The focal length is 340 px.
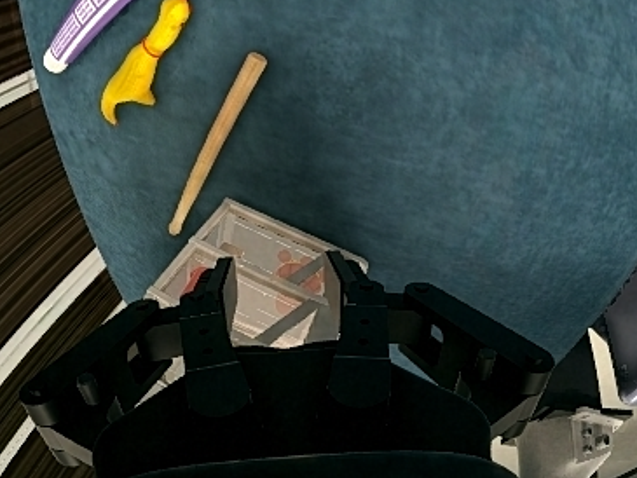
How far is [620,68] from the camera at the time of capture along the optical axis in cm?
15.1

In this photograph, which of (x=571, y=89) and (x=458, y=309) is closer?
(x=458, y=309)

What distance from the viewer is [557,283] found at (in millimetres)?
276

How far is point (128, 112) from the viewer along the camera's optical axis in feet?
0.951

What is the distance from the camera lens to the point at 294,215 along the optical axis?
1.036 ft

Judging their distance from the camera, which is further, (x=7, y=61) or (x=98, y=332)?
(x=7, y=61)

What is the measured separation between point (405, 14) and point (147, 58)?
0.665 feet

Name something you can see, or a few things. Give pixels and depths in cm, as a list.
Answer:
- wooden drumstick [238,95]: 23.7 cm
- yellow rubber chicken [163,37]: 21.2 cm

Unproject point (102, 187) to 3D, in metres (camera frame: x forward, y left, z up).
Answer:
(0.376, 0.279, 0.065)

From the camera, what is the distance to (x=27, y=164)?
515 millimetres

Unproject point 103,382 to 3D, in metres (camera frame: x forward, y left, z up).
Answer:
(0.074, 0.057, -0.041)

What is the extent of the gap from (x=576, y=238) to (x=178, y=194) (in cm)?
39.4

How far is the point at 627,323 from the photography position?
0.373 m

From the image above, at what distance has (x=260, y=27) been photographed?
0.691 feet

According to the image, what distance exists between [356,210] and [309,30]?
5.97 inches

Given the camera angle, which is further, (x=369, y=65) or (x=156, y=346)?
(x=369, y=65)

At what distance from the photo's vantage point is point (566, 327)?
305 mm

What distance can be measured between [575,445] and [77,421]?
61.1cm
